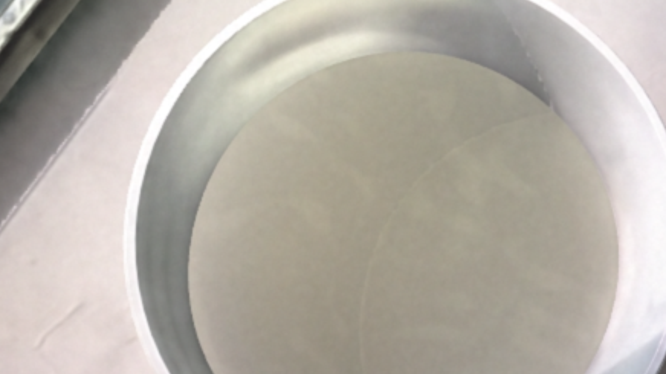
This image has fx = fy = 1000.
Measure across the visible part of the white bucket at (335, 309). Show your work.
True span ≈ 25.2 cm
Edges: (152, 370), (659, 117)
Apparent span = √((659 − 152)² + (370 − 117)²) = 567 px
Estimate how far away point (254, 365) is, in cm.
51.1
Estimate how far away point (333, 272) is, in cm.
52.5
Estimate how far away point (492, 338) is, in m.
0.53
